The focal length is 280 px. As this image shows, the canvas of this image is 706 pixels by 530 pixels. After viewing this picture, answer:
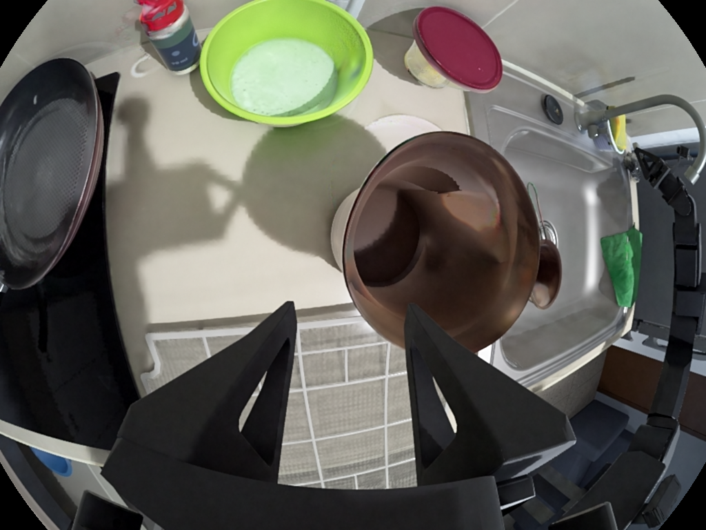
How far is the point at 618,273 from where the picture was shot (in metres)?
0.525

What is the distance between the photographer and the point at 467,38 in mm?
230

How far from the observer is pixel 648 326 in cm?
56.0

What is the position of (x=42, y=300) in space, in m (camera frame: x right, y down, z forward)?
(-0.411, 0.047, 0.199)

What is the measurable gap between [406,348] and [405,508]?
0.259ft

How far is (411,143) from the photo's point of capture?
14.5 centimetres

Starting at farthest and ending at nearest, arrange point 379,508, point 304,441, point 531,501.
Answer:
1. point 531,501
2. point 304,441
3. point 379,508

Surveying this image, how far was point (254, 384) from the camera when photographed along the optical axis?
0.064 metres

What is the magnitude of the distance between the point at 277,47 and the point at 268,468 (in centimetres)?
36.1

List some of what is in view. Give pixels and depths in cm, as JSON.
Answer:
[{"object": "brown container", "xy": [422, 216], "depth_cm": 31.6}, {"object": "gray faucet spout", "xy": [610, 114], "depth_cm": 30.8}, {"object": "light green bowl", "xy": [270, 46], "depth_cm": 23.9}, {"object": "green cloth", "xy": [627, 286], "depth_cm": 50.0}]

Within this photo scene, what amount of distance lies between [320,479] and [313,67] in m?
0.535

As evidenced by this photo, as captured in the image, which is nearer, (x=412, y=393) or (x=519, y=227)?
(x=412, y=393)

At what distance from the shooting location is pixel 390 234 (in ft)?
1.026

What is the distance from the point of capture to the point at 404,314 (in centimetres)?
21.6

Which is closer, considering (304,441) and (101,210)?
(101,210)

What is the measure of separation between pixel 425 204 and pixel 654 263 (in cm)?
97.0

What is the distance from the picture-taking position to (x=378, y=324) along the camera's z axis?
16.0cm

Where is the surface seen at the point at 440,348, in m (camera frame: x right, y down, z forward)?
(0.024, 0.023, 0.071)
